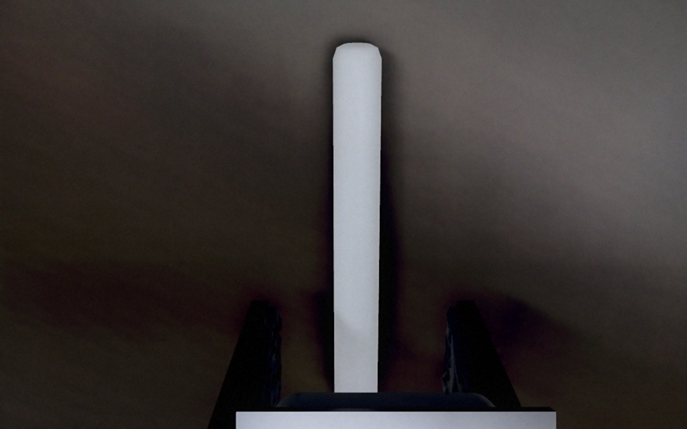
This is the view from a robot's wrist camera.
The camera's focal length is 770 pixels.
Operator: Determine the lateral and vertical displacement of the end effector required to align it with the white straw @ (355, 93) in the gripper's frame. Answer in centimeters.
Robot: 0.2cm left, 5.8cm up
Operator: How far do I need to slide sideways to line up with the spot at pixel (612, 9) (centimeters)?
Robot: 5.6cm right
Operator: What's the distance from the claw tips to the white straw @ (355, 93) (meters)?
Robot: 0.059m
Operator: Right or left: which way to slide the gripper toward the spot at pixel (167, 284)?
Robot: Left
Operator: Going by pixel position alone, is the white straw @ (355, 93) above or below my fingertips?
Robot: Above
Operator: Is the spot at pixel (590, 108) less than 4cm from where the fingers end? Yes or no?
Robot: No
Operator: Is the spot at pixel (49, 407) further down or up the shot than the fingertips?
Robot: Down
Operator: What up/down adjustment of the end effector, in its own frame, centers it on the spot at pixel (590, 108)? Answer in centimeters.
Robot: 5.2cm up
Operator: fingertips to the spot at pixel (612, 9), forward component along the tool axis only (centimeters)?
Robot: 2.1cm
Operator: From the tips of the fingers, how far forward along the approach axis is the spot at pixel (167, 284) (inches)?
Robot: 0.8in
